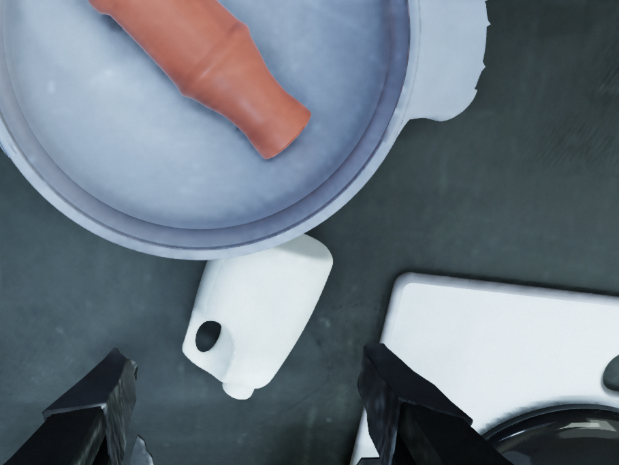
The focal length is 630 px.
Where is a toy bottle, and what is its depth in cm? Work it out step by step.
Position in the image: (261, 110)
Opposite edges: (175, 85), (239, 20)
Size in pixels = sqrt((239 - 175)^2 + (85 - 20)^2) = 91 px
Actual size ≈ 2.7 cm
Distance = focal length * actual size / size in pixels = 630 * 2.7 / 91 = 18.7 cm
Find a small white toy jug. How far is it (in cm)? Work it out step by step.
Position in the image: (294, 272)
Opposite edges: (200, 281), (301, 332)
Size in pixels = sqrt((301 - 200)^2 + (332 - 281)^2) = 113 px
Actual size ≈ 4.2 cm
Distance = focal length * actual size / size in pixels = 630 * 4.2 / 113 = 23.4 cm
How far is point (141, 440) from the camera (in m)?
0.151
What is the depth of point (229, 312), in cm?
22.6
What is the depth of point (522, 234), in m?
0.250
